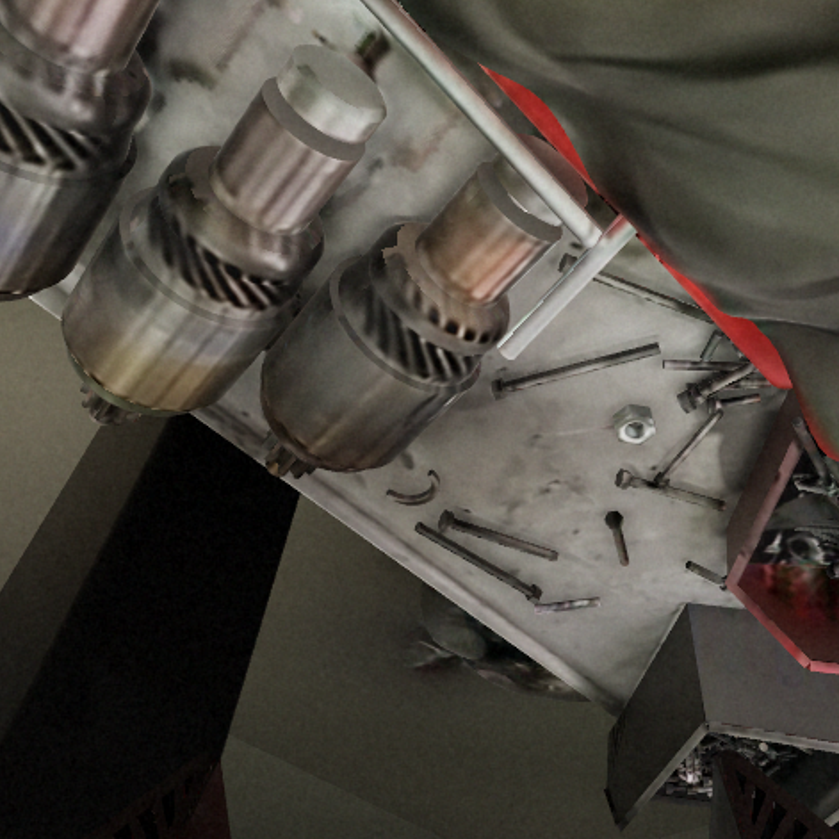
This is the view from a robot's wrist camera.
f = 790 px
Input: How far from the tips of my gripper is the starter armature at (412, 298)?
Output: 0.133 m
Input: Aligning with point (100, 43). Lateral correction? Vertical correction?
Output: left: 0.095 m, then up: 0.118 m
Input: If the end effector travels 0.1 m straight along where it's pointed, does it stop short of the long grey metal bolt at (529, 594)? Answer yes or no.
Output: yes
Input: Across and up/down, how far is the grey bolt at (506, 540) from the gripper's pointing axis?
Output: right: 0.001 m, then down: 0.089 m
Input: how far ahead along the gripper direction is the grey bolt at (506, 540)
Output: 0.227 m
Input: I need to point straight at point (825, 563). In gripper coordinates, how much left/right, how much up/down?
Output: right: 0.143 m, then down: 0.090 m
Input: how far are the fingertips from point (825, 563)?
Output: 0.269 m
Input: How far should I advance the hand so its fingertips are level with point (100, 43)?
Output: 0.104 m
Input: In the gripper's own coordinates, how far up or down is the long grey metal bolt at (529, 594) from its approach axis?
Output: down: 0.127 m
